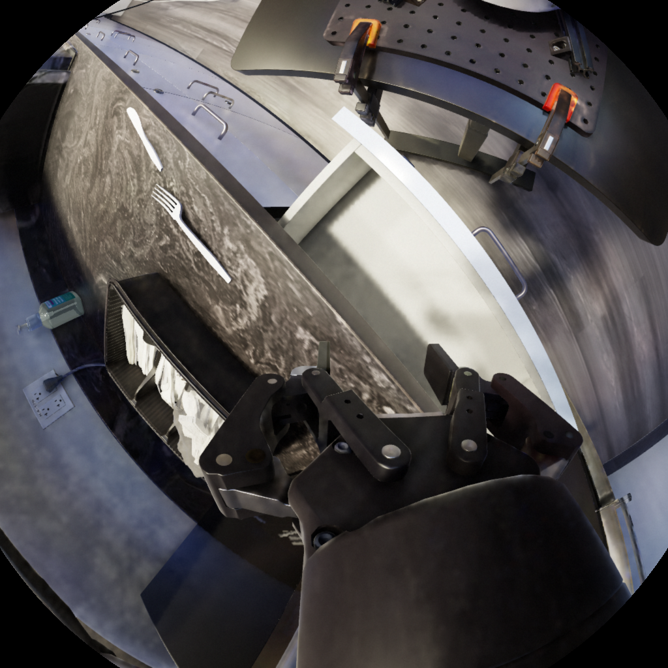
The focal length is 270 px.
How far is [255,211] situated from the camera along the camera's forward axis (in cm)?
26.0

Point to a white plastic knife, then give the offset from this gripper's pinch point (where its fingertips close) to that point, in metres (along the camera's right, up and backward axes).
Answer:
(132, 115), offset (-0.330, 0.342, -0.063)

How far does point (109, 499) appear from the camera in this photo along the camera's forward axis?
1.257 ft

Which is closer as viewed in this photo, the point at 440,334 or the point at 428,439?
the point at 428,439

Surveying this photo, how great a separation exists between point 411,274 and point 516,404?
306 mm

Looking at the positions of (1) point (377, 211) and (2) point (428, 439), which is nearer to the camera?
(2) point (428, 439)

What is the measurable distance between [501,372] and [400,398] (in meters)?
0.234

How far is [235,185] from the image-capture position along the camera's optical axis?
26.4 centimetres

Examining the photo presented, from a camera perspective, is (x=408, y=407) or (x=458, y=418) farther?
(x=408, y=407)

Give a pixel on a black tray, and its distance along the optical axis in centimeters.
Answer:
[153,299], 29.6 centimeters

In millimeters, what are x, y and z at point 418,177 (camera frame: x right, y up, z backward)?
(79, 146, -219)

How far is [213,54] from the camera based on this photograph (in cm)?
82.5

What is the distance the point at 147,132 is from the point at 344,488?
0.450 m

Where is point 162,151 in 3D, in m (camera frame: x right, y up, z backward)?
(-0.221, 0.235, -0.248)

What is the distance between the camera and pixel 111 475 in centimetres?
41.8

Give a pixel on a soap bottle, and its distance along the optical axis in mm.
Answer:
(53, 316), 412 mm

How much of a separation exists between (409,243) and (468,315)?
13.7cm

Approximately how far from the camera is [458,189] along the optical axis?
2.756 ft

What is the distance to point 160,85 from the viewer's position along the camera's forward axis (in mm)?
330

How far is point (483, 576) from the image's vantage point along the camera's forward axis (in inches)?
0.90
